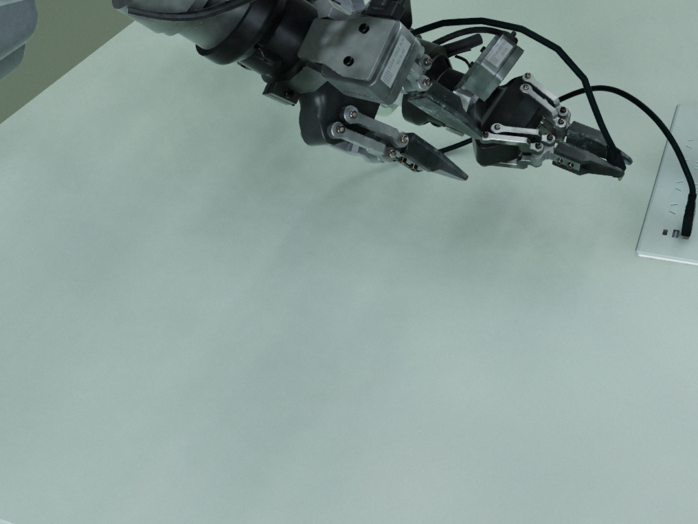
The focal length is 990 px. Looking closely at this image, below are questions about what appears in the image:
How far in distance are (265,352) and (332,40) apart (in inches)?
13.89

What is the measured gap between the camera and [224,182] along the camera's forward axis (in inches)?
41.68

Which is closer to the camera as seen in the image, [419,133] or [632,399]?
[632,399]

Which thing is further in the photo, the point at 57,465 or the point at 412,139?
the point at 57,465

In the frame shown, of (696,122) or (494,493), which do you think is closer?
(494,493)

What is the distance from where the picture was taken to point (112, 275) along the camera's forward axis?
0.939m

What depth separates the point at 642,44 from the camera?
1246 mm

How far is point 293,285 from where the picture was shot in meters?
0.905

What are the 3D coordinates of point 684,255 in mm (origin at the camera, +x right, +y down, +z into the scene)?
(301, -6, 890)

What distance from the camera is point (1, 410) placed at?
801 mm

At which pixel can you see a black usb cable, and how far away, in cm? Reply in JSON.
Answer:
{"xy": [434, 25], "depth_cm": 81.9}

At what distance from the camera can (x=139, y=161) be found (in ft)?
3.641

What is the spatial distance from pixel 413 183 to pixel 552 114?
209 mm

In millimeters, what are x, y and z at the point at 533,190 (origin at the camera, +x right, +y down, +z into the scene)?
(186, -73, 1001)

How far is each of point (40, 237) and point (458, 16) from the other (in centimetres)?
66.6

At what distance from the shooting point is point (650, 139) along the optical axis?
1.062 meters

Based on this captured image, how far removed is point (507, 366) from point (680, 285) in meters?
0.184

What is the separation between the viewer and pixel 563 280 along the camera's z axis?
2.890 feet
